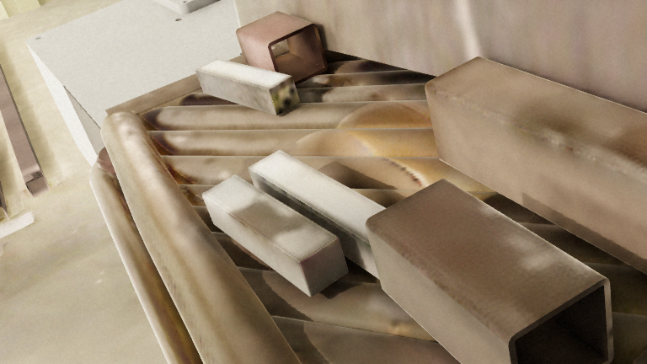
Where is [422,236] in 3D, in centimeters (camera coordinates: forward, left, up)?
(17.3, -2.4, -1.3)

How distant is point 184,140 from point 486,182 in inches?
5.82

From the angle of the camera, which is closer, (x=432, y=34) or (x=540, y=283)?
(x=540, y=283)

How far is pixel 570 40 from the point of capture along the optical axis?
7.95 inches

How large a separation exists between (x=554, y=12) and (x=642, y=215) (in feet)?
0.217

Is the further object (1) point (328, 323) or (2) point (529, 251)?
(1) point (328, 323)

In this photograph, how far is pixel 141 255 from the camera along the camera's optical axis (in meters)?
0.282

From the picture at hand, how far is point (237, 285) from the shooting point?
8.24 inches

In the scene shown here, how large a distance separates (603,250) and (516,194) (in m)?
0.032

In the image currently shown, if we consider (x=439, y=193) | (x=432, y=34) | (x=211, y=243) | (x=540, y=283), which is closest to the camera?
(x=540, y=283)

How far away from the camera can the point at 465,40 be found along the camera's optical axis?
9.58 inches

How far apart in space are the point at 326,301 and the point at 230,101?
0.166 meters

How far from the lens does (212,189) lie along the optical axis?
0.787 feet

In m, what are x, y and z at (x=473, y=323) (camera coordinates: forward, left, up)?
(0.150, -0.031, -0.029)

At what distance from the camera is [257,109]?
12.81 inches

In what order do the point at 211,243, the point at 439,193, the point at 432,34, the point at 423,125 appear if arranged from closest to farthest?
the point at 439,193 → the point at 211,243 → the point at 432,34 → the point at 423,125

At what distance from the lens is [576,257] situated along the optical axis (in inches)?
7.75

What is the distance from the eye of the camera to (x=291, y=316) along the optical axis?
0.207 meters

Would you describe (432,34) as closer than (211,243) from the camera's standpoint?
No

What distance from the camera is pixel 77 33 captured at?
106.7cm

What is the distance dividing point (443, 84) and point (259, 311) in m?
0.089

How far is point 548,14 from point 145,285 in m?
0.165

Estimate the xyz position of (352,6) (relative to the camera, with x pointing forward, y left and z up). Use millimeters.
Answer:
(302, -12, 73)
